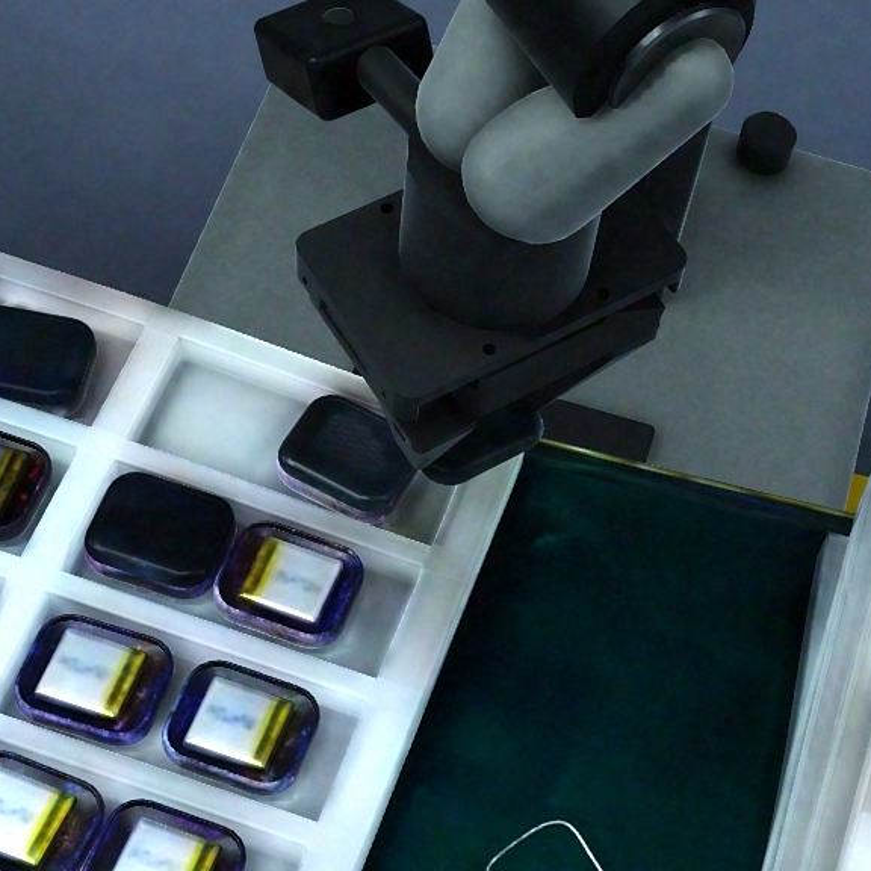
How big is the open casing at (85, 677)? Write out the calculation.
Real span ≈ 4.8 cm
Edge pixels: (26, 659), (164, 701)
Span in the image = √((164 - 26)² + (701 - 659)²) = 144 px
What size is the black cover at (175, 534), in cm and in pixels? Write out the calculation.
Real span ≈ 4.6 cm
Edge pixels: (96, 510), (222, 549)
Span in the image = √((222 - 96)² + (549 - 510)²) = 132 px
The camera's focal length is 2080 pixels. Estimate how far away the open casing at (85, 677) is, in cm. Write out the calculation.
Distance from the camera = focal length × real span / span in the image = 2080 × 4.8 / 144 = 69.3 cm
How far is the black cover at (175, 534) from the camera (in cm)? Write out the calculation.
Distance from the camera = focal length × real span / span in the image = 2080 × 4.6 / 132 = 72.5 cm
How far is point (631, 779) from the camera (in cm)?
73.4
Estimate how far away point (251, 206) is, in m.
1.411
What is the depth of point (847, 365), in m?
1.428
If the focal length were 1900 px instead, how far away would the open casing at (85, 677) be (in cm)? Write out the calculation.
Distance from the camera = focal length × real span / span in the image = 1900 × 4.8 / 144 = 63.3 cm
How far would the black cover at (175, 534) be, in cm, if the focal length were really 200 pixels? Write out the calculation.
Distance from the camera = focal length × real span / span in the image = 200 × 4.6 / 132 = 7.0 cm
